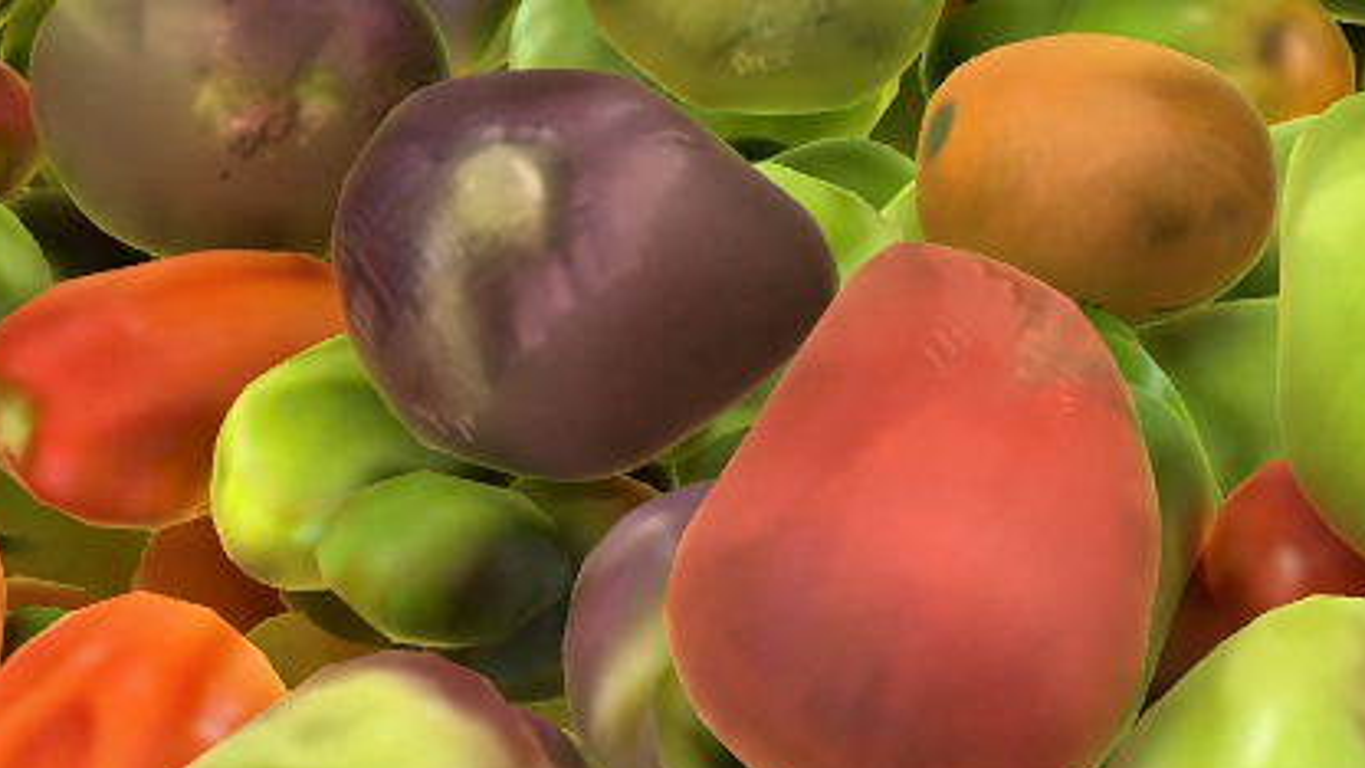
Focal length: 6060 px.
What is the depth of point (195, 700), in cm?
63.8
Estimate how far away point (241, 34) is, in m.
0.69
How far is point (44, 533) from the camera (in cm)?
73.8
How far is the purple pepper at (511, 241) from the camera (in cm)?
64.0
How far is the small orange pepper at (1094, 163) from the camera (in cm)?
69.4
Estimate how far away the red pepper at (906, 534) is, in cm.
58.4
